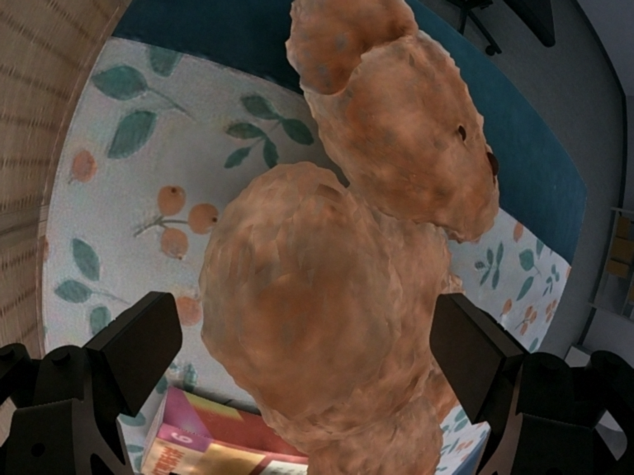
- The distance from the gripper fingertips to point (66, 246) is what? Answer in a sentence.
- The Euclidean distance from the gripper fingertips to point (66, 246) is 19.9 cm.
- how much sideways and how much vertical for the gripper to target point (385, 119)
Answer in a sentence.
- The gripper is lined up with point (385, 119) once it moves 3.5 cm right and 7.0 cm up.
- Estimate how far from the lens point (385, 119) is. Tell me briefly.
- Measured from the camera, point (385, 119) is 11.6 cm away.
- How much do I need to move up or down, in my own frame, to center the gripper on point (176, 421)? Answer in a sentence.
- In the gripper frame, the vertical correction needed to align with point (176, 421) is 13.3 cm down.
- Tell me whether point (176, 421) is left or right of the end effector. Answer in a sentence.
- The lateral correction needed for point (176, 421) is to the left.
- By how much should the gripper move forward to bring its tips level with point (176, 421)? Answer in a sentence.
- In the gripper's forward direction, the gap from the tips to point (176, 421) measures 4.5 cm.
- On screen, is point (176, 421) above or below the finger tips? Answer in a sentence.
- Point (176, 421) appears below the finger tips in the shot.
